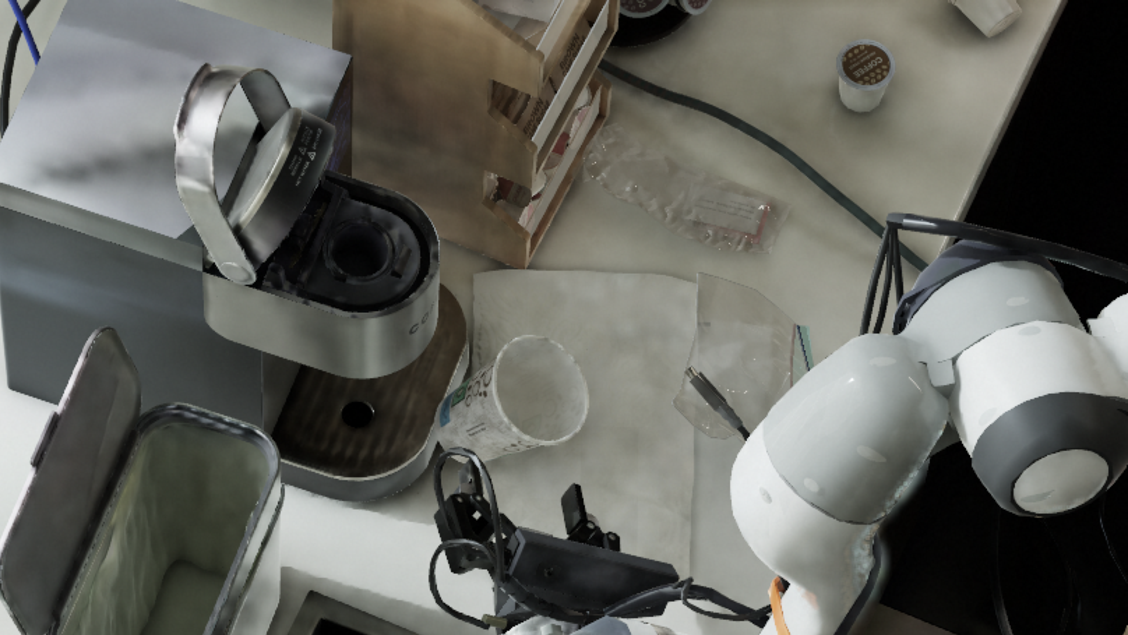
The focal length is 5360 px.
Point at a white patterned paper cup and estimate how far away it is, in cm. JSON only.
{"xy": [542, 371], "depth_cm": 422.9}
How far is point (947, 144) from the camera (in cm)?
444.1
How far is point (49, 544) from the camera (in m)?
3.943
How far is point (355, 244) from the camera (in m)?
4.080
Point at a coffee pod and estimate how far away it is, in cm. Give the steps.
Pixel: (867, 62)
Opposite edges: (866, 39), (866, 111)
Apparent span = 111 - 39 = 72 px
Actual span ~ 6.1 cm
Distance = focal length * actual span / apparent span = 5360 * 6.1 / 72 = 454.1 cm
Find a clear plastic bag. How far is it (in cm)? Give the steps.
Pixel: (652, 173)
Opposite edges: (583, 150), (775, 239)
Apparent span = sqrt((775 - 583)**2 + (239 - 150)**2) = 212 px
Actual span ~ 17.4 cm
Distance = focal length * actual span / apparent span = 5360 * 17.4 / 212 = 439.9 cm
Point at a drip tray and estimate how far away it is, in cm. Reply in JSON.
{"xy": [348, 490], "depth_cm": 424.7}
